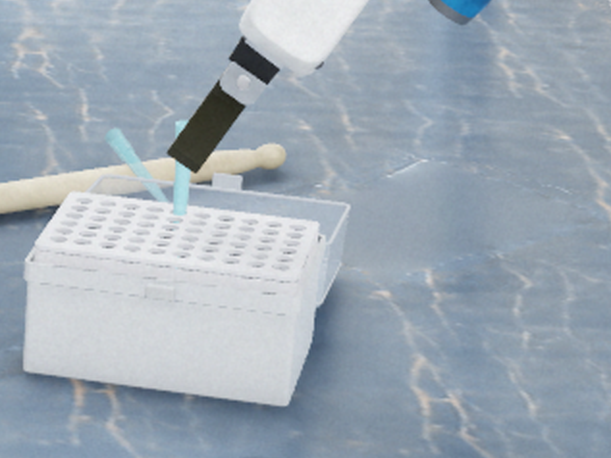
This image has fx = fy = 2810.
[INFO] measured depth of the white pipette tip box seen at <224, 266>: 1.16m
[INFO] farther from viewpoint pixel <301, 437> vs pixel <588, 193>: pixel <588, 193>
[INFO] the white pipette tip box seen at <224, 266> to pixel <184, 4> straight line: 0.65m
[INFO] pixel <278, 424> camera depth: 1.16m
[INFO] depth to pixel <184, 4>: 1.79m
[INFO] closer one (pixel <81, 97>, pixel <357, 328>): pixel <357, 328>
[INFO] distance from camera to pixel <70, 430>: 1.14m
